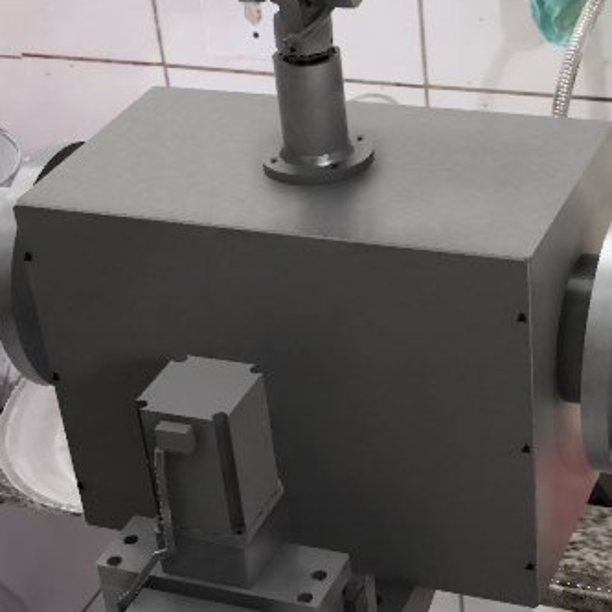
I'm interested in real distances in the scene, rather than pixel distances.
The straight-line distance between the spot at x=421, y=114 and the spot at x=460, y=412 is 211 millimeters.
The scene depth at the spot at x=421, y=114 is 1017 millimeters.
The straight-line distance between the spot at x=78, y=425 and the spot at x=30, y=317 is 76 millimeters.
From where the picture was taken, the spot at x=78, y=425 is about 1036 millimeters away.
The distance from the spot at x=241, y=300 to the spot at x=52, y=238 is 124 millimeters.
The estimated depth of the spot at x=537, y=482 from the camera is 916 millimeters.
